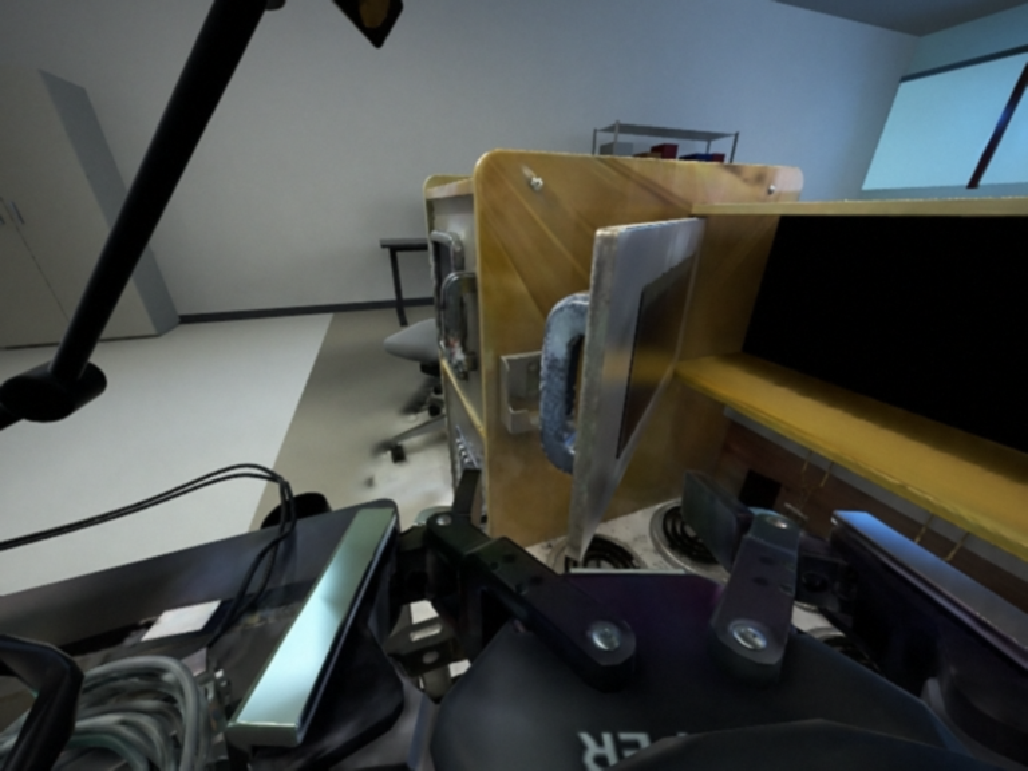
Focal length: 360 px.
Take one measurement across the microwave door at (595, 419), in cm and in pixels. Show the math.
Real size: about 17.1 cm
Edge pixels: (566, 555), (637, 223)
Size in the image = sqrt((637 - 566)^2 + (555 - 223)^2) = 340 px
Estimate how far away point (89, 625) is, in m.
0.259
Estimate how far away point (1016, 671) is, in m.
0.064
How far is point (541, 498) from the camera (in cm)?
46.1
